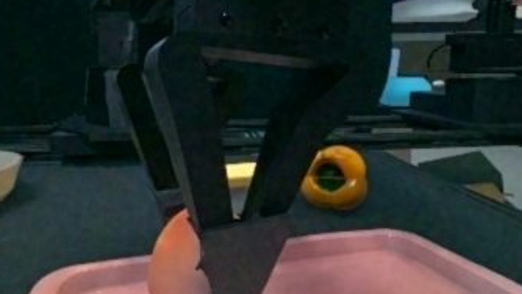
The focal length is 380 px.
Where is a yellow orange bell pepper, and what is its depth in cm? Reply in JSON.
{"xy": [330, 190], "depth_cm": 30.2}
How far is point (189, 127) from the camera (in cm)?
8.3
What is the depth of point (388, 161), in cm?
44.7
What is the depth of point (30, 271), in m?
0.221
